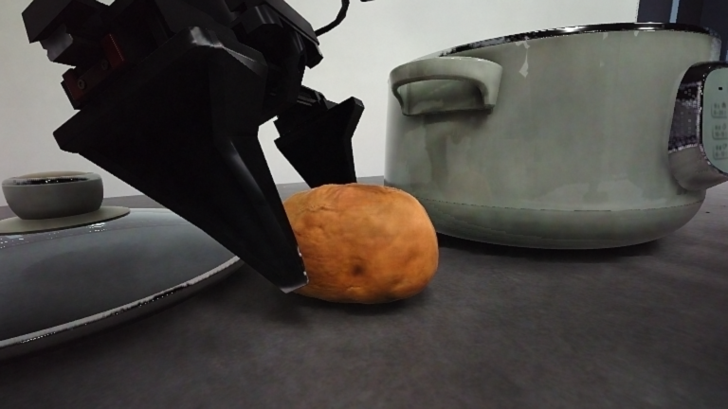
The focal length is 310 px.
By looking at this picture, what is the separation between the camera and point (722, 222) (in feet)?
0.912

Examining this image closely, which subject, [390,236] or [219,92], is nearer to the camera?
[219,92]

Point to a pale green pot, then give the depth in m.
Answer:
(641, 137), 0.170 m

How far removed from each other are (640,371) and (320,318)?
0.119m

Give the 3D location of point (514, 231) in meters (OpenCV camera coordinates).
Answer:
(0.094, 0.017, 0.194)

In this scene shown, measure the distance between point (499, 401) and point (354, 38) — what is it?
0.705 meters

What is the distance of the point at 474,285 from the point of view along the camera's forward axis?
0.170 meters

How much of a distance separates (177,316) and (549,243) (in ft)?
0.692

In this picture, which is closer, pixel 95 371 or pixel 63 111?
pixel 95 371

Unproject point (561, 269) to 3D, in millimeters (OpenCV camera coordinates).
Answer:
(119, 39, 188)

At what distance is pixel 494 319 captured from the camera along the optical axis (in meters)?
0.137

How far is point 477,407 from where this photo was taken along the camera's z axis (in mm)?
92

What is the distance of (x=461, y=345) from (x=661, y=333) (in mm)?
81

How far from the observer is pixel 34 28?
0.070 metres

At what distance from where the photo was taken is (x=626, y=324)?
0.131 metres

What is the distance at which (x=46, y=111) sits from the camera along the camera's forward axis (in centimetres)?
46.9

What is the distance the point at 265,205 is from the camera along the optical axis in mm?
102

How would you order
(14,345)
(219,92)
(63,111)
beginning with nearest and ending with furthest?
(219,92), (14,345), (63,111)
